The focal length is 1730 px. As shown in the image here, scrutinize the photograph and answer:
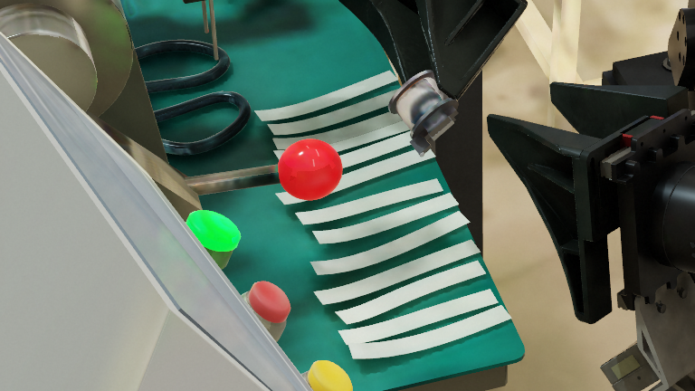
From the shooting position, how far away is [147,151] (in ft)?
2.604

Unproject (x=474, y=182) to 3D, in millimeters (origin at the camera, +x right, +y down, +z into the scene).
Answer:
(137, -14, 1867)

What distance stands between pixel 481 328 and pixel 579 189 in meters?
0.136

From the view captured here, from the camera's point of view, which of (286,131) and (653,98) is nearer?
(653,98)

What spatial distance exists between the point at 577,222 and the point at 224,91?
33.6 centimetres

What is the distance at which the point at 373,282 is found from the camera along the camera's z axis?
3.348ft

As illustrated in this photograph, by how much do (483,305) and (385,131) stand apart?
6.67 inches

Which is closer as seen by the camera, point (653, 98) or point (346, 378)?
point (346, 378)

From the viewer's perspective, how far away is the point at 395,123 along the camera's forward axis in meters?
1.130

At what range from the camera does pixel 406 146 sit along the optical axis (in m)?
1.112

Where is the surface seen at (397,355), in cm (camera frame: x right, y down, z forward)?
(2.8, 9.0, 97.5)

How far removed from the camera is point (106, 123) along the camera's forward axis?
0.778 meters

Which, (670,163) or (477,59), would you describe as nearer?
(670,163)

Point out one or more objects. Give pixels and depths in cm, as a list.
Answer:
- spool [422,96]: 98.1 cm

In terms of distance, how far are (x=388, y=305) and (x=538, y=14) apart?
1.316 metres

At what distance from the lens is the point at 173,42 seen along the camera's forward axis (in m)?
1.198

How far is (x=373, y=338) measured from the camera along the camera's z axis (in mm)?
983

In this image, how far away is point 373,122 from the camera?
1.132m
